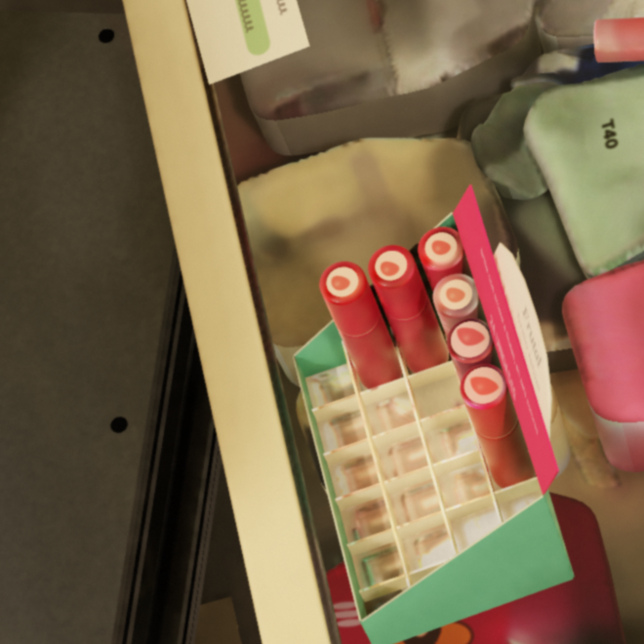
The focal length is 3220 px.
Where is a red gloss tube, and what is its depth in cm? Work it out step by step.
Position in the image: (422, 350)
Edge pixels: (398, 343), (439, 327)
Span in pixels = √((439 - 398)² + (343 - 327)²) = 44 px
Actual span ≈ 1.7 cm
Depth = focal length · actual span / span in pixels = 3220 · 1.7 / 44 = 124.4 cm
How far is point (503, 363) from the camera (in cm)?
112.0
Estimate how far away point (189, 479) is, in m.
1.90
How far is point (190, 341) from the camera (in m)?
1.94
